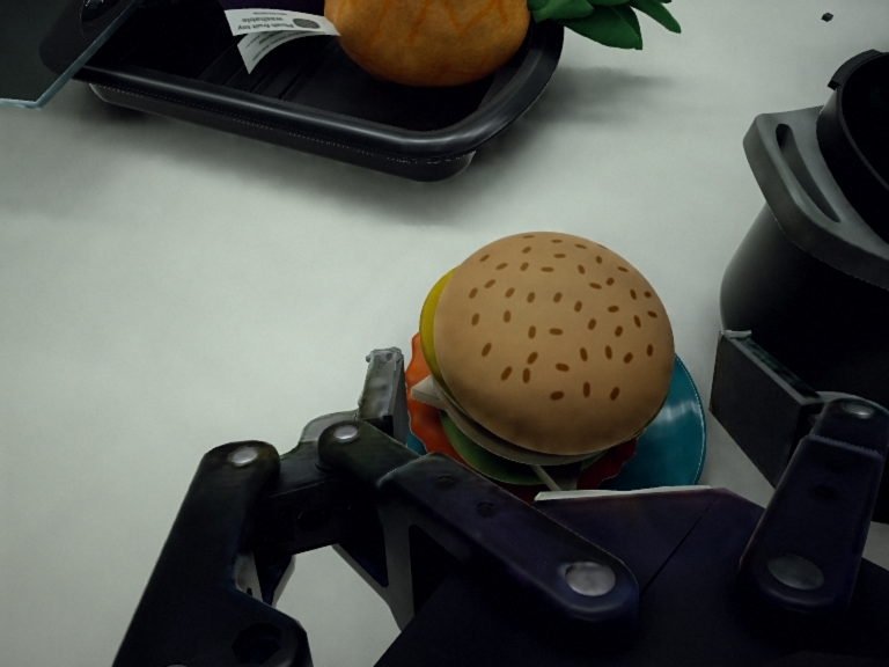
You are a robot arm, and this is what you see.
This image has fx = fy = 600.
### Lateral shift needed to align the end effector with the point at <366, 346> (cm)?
left by 6.0 centimetres

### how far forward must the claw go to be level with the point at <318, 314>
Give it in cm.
~6.4 centimetres

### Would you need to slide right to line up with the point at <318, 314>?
no

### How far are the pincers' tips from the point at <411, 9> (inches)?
~6.6 inches

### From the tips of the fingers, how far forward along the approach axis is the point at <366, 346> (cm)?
~5.1 centimetres

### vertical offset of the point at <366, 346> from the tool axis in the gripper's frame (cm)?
down by 1.9 centimetres

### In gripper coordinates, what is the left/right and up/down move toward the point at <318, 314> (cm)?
left by 7.9 centimetres and down by 1.1 centimetres

